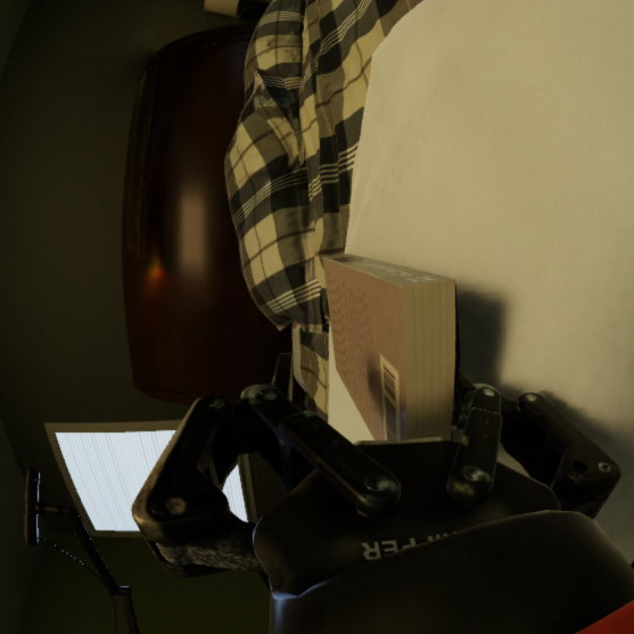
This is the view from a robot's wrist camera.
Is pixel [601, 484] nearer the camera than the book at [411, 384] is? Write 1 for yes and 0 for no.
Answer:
1
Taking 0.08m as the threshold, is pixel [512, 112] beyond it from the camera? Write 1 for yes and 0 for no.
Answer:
1
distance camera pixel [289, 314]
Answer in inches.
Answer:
33.7in
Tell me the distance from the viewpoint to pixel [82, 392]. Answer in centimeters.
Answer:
148.1cm
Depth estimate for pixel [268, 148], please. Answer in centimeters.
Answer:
77.6cm
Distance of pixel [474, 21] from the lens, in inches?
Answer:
4.9in
